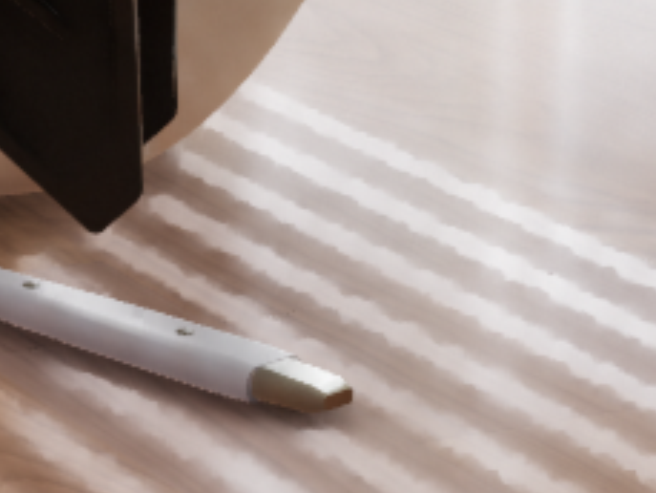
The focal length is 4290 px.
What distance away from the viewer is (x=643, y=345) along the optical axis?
2.743 ft

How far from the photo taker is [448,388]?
808mm

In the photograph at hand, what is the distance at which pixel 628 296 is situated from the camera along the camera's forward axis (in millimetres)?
867

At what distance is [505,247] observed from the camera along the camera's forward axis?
0.899m

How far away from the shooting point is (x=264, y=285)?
869mm

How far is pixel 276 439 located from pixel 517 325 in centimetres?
8.7

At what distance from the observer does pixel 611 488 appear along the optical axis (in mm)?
755

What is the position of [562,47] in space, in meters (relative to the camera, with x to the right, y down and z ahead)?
(0.059, -0.050, 1.072)

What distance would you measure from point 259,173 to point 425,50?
4.93 inches

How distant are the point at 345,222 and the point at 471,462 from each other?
0.513ft

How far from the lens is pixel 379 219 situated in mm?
918

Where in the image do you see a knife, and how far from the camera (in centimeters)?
(67,319), 82.2 centimeters

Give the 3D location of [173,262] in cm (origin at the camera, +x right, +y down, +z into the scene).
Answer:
(-3.2, 0.3, 88.4)

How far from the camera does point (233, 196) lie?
933 millimetres

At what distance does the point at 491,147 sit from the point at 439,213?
5.7 cm
